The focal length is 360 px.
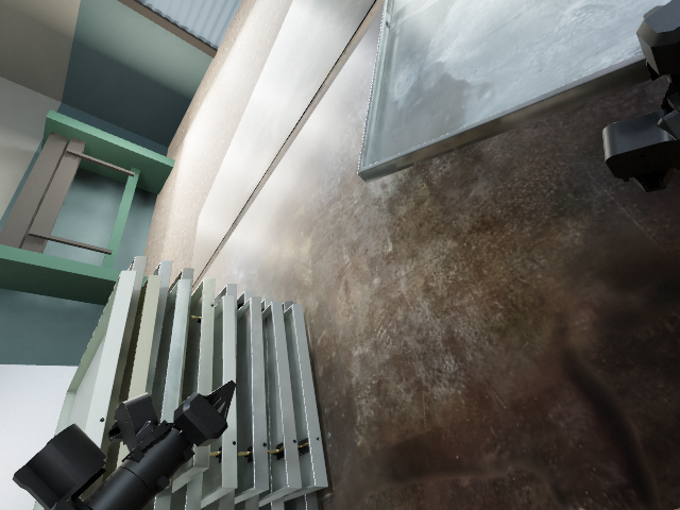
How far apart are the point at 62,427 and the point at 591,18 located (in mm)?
1452

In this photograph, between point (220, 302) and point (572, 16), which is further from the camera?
point (220, 302)

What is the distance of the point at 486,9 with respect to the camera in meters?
0.505

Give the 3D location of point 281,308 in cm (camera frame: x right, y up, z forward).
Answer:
(-14.8, -13.5, 89.8)

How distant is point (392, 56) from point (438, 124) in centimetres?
23.0

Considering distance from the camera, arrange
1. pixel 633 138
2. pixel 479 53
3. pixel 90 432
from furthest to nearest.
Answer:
pixel 90 432, pixel 479 53, pixel 633 138

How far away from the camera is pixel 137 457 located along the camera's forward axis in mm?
430

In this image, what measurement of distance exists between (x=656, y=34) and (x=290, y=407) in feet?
2.484

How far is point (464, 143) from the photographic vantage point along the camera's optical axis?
1.510 ft

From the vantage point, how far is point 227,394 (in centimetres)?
51.2

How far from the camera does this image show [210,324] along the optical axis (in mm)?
783

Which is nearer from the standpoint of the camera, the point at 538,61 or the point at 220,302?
the point at 538,61

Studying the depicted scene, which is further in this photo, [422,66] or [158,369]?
[158,369]

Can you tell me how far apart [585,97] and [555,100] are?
26mm

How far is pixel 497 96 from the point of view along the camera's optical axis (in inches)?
17.59

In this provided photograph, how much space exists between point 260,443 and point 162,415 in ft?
0.617

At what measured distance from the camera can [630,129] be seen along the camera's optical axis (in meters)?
0.294

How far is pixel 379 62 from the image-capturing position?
0.657 meters

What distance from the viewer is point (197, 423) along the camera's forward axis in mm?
430

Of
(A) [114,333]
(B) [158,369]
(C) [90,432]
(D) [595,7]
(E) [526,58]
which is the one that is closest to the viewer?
(D) [595,7]

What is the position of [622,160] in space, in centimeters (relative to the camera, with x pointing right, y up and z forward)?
(23.9, 8.0, 30.3)

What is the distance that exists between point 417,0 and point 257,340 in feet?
2.456

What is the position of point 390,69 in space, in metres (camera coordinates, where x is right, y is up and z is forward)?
(0.092, 0.337, 0.650)
